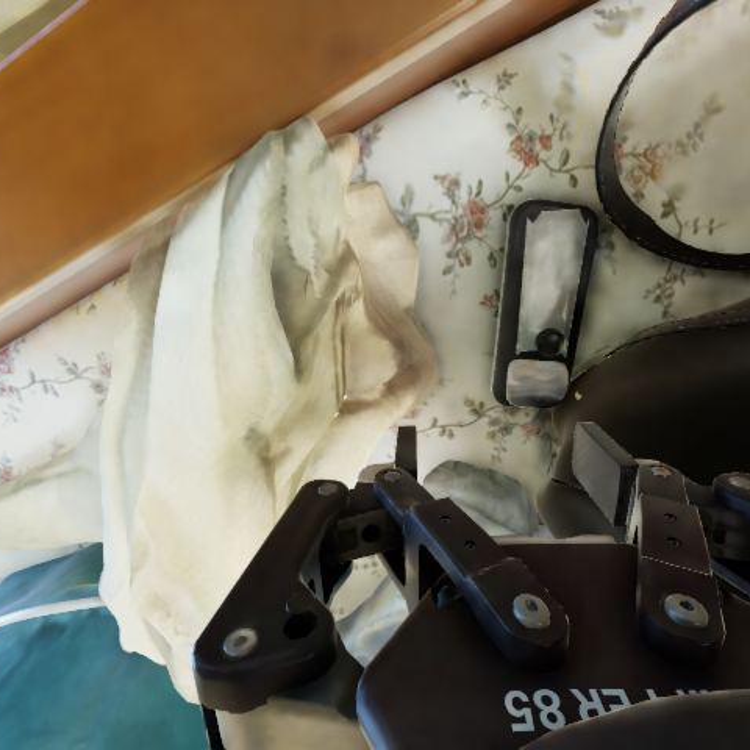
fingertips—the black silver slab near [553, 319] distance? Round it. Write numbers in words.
fourteen centimetres
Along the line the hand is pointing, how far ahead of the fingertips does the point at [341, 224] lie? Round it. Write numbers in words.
two centimetres
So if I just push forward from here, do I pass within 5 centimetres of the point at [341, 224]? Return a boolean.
false
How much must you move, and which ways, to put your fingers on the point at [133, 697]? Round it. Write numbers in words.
twenty centimetres left; eighteen centimetres down; two centimetres forward
